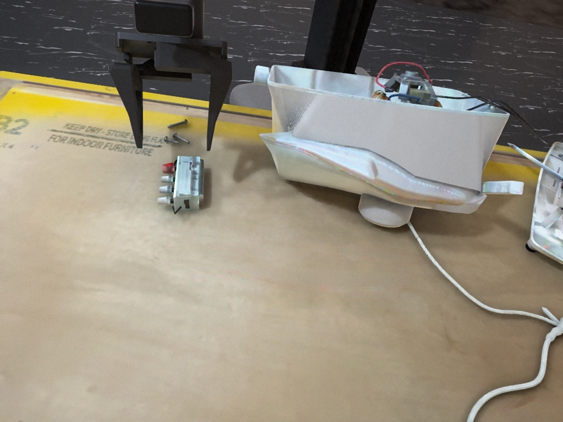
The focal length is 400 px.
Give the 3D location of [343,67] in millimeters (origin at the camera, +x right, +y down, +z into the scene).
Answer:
(158, -366, 1026)

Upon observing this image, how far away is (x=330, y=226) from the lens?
454mm

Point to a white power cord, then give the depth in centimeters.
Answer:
(551, 336), 39.2 centimeters

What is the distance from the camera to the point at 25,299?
355 millimetres

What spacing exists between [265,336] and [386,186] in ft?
0.60

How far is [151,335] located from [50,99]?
0.36 meters

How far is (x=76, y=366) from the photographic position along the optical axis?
32.6 cm

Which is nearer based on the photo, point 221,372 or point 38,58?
point 221,372

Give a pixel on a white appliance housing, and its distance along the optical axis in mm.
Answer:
[397, 175], 391 mm

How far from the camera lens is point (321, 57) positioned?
3.314 ft

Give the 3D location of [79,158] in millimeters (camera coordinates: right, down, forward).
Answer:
(-234, -61, 465)

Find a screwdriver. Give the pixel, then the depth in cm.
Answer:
(519,150), 54.1 cm

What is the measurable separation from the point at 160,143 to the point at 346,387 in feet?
1.15

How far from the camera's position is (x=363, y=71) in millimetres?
1276

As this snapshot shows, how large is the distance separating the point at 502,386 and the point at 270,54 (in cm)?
150.2

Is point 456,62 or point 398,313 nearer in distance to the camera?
point 398,313

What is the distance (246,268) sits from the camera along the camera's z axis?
40.4cm

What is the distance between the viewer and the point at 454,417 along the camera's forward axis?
0.34 meters

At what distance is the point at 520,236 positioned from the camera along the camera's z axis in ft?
1.59

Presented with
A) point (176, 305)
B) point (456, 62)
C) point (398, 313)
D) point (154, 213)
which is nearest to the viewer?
point (176, 305)
